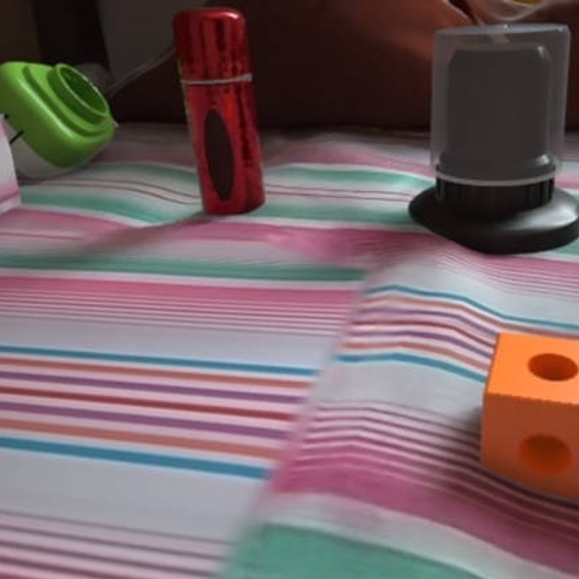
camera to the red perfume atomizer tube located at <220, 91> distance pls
Roughly 20.3 centimetres from the viewpoint.

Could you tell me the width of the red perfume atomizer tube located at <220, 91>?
Maybe 2.3 centimetres.

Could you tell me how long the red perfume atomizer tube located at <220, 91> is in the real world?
Approximately 6.8 centimetres.

